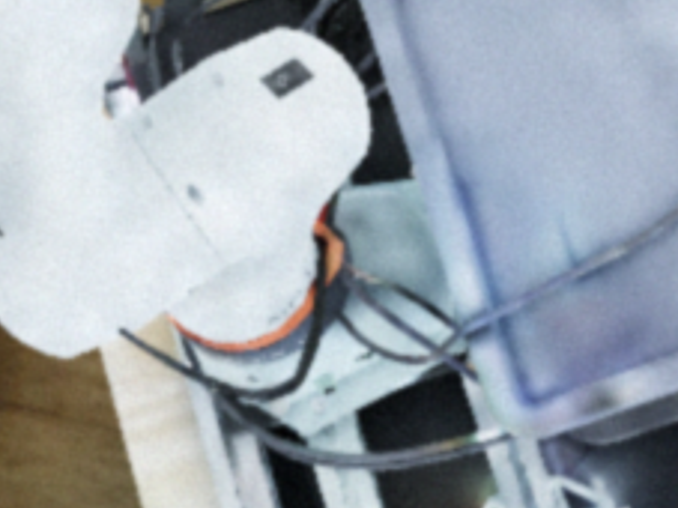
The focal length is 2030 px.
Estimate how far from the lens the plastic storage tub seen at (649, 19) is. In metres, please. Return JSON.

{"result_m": 1.37}

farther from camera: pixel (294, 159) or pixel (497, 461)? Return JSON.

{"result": "pixel (497, 461)"}

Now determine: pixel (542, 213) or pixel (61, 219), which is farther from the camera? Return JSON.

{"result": "pixel (542, 213)"}

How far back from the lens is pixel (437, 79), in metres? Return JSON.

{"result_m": 1.41}

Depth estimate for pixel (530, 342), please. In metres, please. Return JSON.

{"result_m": 1.35}

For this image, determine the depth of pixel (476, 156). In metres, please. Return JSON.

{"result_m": 1.39}

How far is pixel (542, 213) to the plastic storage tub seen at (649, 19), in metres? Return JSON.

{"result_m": 0.15}

